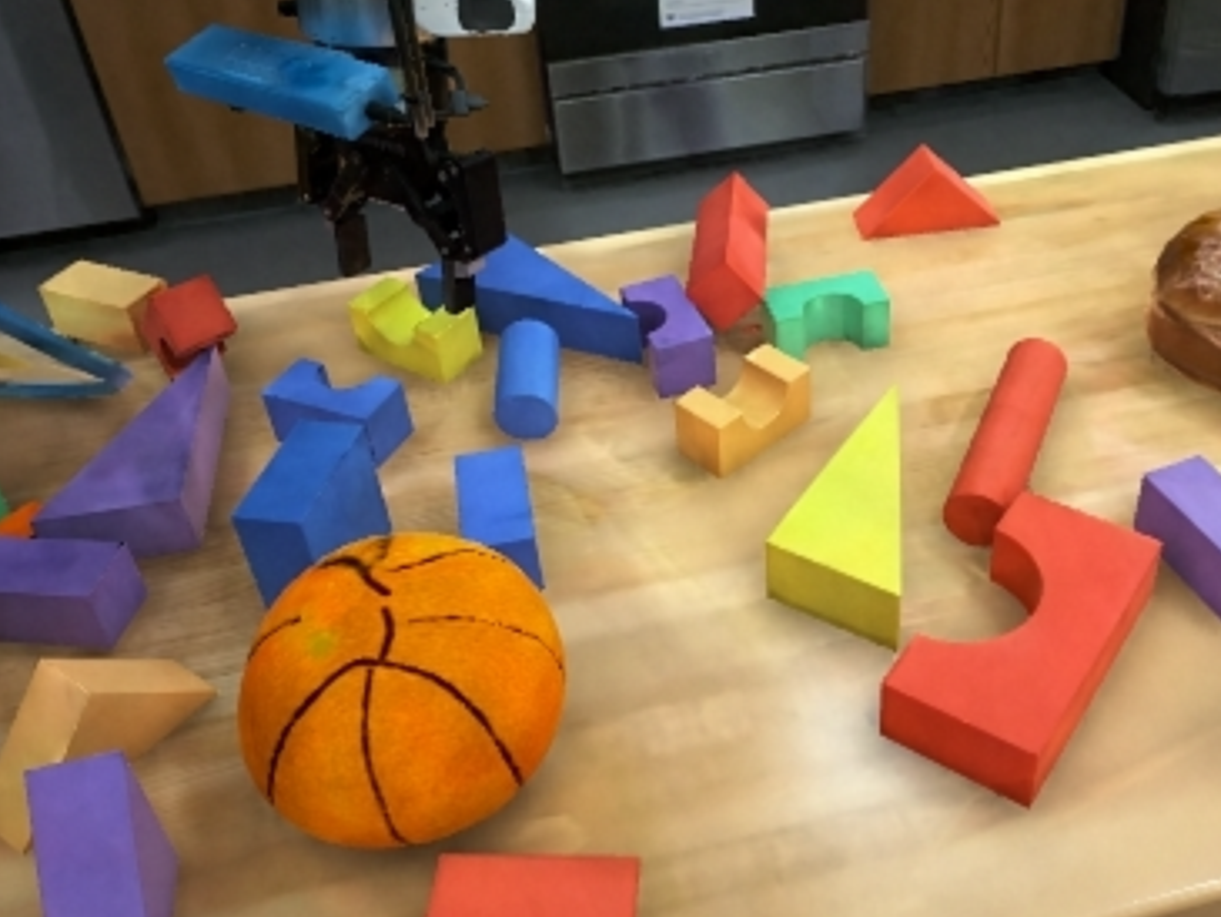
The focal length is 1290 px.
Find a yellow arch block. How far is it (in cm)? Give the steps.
Pixel: (386, 302)
Endpoints: (347, 302), (481, 355)
Size in pixels = sqrt((481 - 347)**2 + (355 - 302)**2) = 144 px
Actual size ~ 9.0 cm
Distance = focal length * actual size / size in pixels = 1290 * 9.0 / 144 = 80.6 cm
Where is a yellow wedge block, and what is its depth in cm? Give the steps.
Pixel: (858, 537)
Endpoints: (786, 517), (899, 517)
Size in pixels = 899 - 786 = 113 px
Actual size ~ 5.7 cm
Distance = focal length * actual size / size in pixels = 1290 * 5.7 / 113 = 65.1 cm
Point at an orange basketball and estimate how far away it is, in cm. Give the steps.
Pixel: (393, 751)
Endpoints: (241, 689), (564, 689)
Size in pixels = 564 - 241 = 323 px
Actual size ~ 12.9 cm
Distance = focal length * actual size / size in pixels = 1290 * 12.9 / 323 = 51.5 cm
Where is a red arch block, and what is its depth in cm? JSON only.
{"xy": [1018, 711], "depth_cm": 55.2}
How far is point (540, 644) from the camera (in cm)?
54.4
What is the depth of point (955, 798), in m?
0.563
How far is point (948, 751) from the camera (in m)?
0.567
